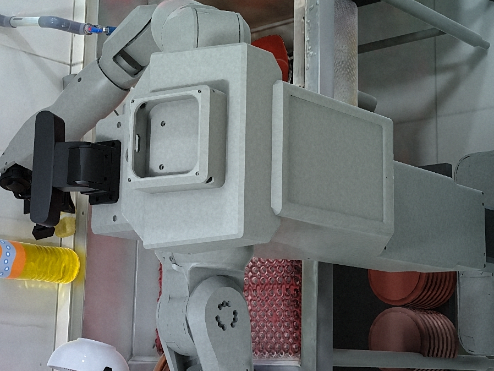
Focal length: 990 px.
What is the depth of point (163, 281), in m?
1.52
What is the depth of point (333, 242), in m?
1.59
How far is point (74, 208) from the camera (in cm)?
231.8
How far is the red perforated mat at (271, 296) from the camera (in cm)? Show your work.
True size ≈ 19.8 cm
Endpoints: (271, 355), (272, 261)
Size in the image = √((272 − 271)² + (355 − 261)²) = 94 px
Distance from the camera = focal length × true size ÷ size in the image = 990 × 19.8 ÷ 94 = 208.5 cm
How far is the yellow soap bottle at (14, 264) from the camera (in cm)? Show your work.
True size ≈ 8.3 cm
Endpoints: (13, 278), (17, 241)
Size in the image = √((17 − 13)² + (278 − 241)²) = 37 px
Distance from the camera = focal length × true size ÷ size in the image = 990 × 8.3 ÷ 37 = 222.1 cm
